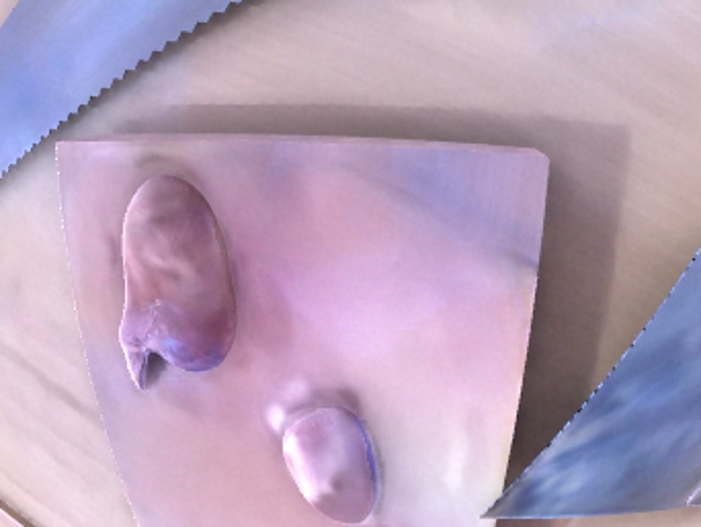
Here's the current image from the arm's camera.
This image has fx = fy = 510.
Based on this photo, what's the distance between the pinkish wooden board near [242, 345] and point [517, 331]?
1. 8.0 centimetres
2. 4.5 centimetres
1
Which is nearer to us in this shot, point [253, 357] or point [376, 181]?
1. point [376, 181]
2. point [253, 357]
1
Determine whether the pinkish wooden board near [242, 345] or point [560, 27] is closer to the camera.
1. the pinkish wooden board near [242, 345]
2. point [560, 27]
2
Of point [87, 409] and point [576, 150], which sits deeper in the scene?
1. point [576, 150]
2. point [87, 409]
2
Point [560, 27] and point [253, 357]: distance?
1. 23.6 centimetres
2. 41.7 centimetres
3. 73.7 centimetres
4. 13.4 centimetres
4
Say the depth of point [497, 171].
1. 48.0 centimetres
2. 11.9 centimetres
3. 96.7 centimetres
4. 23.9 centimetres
2
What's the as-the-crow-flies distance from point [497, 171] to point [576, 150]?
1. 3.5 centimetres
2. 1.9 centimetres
1
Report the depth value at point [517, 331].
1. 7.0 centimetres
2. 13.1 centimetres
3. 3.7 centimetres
2
